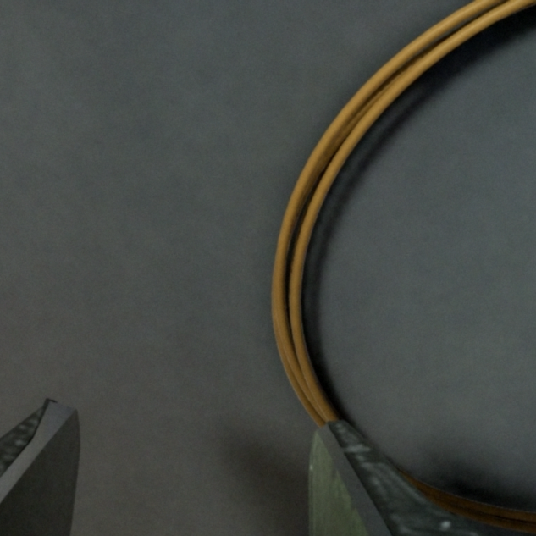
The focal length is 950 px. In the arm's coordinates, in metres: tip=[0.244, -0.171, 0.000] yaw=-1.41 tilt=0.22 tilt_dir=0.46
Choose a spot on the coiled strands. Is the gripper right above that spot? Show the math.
Coiled strands: at (372, 96)
Going straight down, the gripper lands at: (214, 255)
Gap right in the picture ~ 0.024 m
Gap up in the picture ~ 0.036 m
Picture right, in the arm's axes = (cos(yaw), sin(yaw)) = (cos(-1.41), sin(-1.41)) = (0.160, -0.987)
Picture up, in the arm's axes = (-sin(yaw), cos(yaw)) = (0.987, 0.160)
Move = gap right * picture right + gap up * picture up = 0.024 * (0.160, -0.987) + 0.036 * (0.987, 0.160) = (0.039, -0.018) m
Goal = tip + move = (0.244, -0.171) + (0.039, -0.018) = (0.283, -0.189) m
Distance to move = sqrt(0.039**2 + (-0.018)**2) = 0.043 m
Lined up (within 0.02 m)? 0.043 >= 0.02, so no
